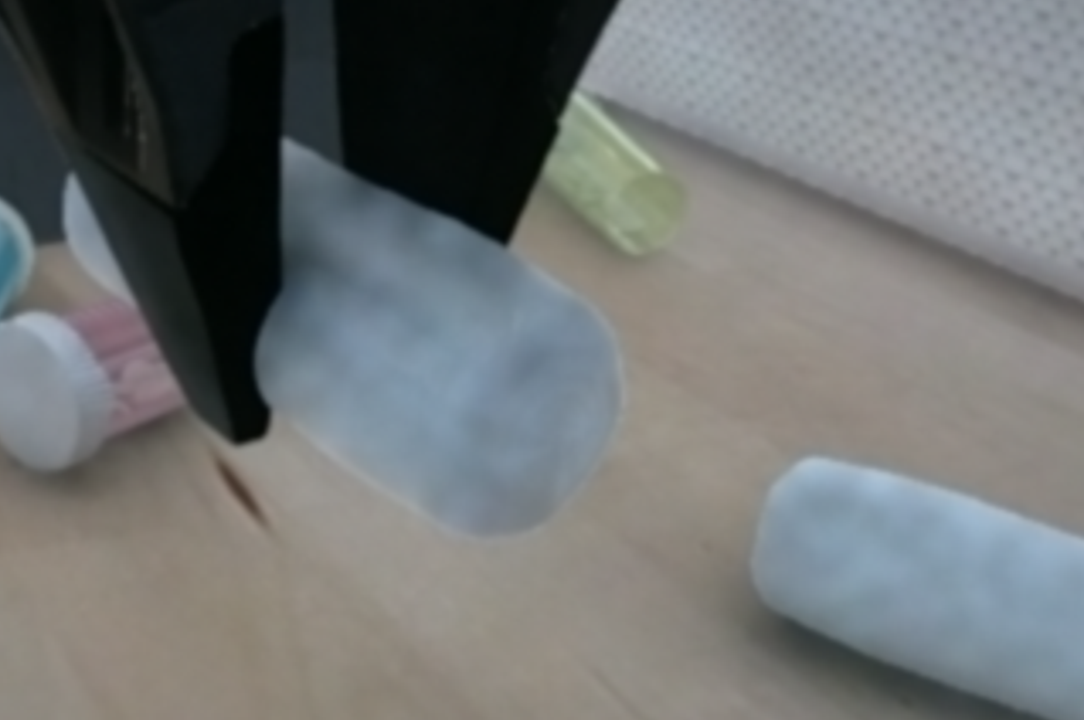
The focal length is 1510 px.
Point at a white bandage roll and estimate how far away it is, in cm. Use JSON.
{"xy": [392, 375], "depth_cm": 14.0}
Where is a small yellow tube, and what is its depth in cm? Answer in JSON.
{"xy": [603, 168], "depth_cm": 37.3}
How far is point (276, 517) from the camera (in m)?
0.261
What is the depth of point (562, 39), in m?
0.158
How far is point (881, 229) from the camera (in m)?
0.404
